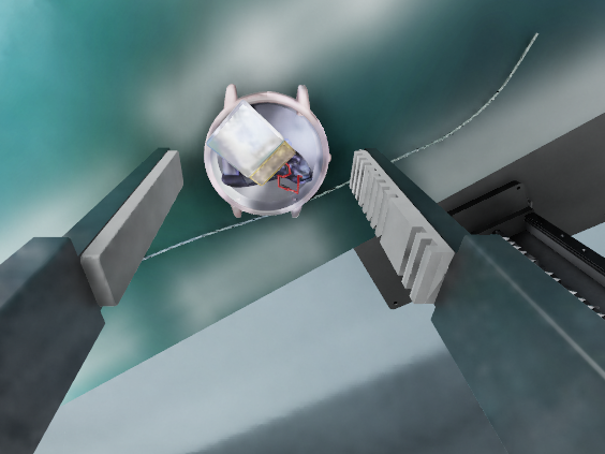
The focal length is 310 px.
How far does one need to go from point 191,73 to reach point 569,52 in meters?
0.122

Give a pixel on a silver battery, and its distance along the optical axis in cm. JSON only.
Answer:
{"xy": [246, 140], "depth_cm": 9.7}

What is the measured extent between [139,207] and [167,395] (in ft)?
5.667

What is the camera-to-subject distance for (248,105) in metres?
0.092

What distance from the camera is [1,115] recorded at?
3.71 inches

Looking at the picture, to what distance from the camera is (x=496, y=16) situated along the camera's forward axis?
0.327 ft

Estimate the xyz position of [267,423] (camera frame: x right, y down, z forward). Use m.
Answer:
(-0.202, 1.058, 1.654)

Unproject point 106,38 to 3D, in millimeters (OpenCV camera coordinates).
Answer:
(-60, -58, 88)

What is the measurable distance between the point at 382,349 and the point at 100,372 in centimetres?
139.3

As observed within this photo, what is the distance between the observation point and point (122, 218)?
2.23 inches

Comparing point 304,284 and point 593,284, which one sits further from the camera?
point 304,284

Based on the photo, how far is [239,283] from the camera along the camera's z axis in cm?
14.5

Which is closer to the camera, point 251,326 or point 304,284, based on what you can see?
point 304,284

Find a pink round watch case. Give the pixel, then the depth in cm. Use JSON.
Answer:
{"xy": [303, 128], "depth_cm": 10.5}

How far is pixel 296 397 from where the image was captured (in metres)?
1.547

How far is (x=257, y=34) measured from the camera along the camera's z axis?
93 mm

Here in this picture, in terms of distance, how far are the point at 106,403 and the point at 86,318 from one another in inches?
73.89

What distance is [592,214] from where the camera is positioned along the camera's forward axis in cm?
69.8

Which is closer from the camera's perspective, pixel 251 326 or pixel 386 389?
pixel 251 326
